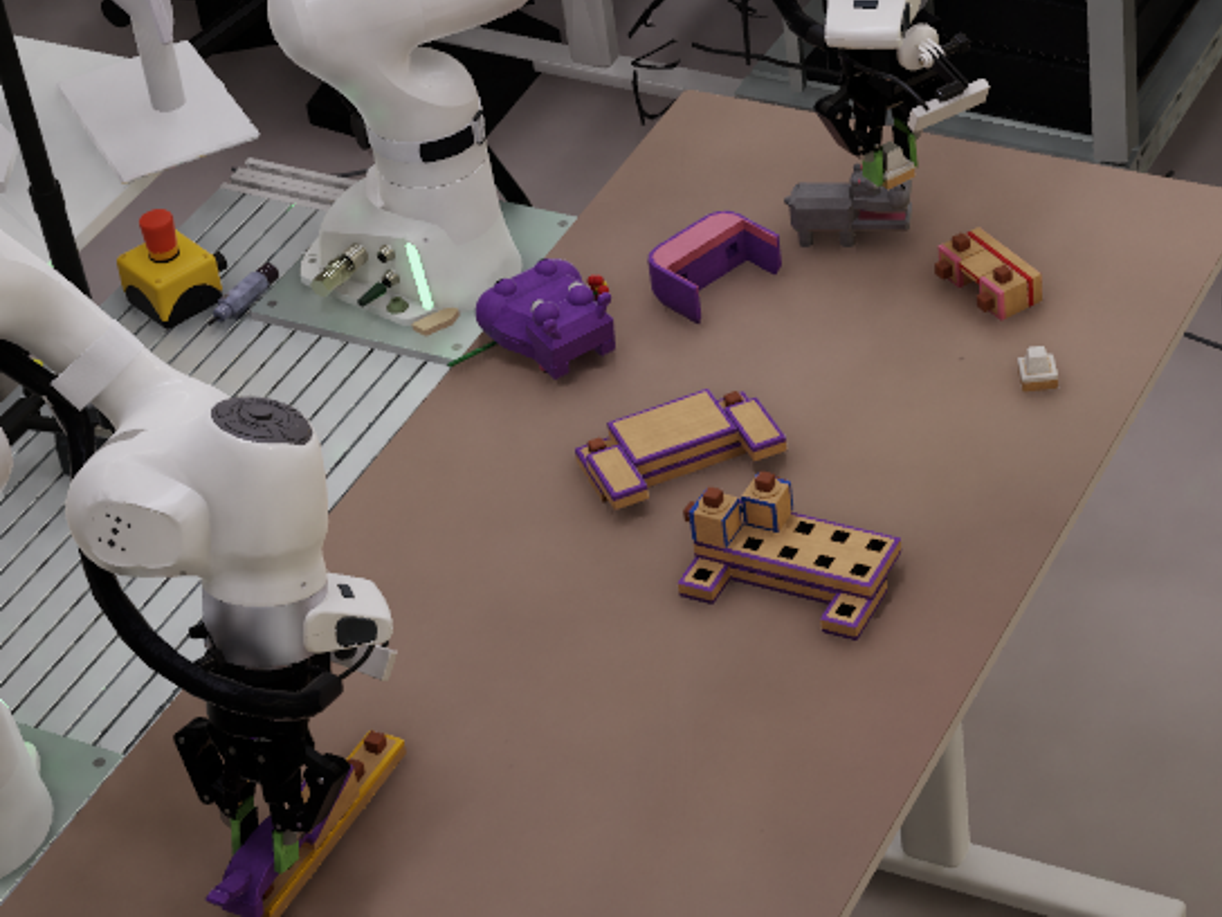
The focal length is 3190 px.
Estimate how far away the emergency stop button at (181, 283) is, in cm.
322.4
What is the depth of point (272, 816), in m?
2.31
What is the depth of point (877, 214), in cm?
297.8
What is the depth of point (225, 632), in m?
2.24
